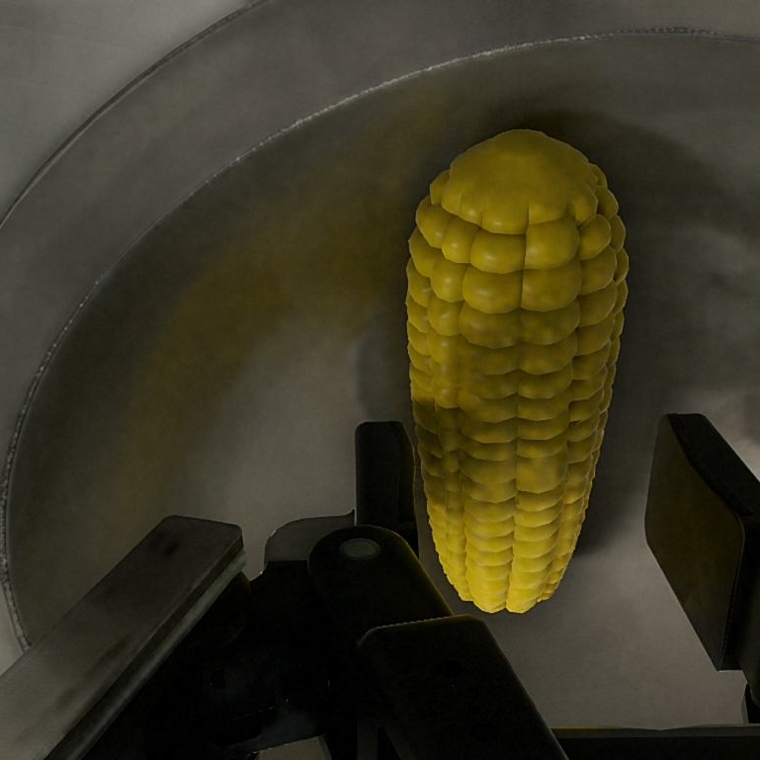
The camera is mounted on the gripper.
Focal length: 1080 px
### please estimate depth for the yellow corn cob at (506, 253)
Round it.
5in

### Would the yellow corn cob at (506, 253) make it through a 2.6in-wide passage? Return a boolean.
true

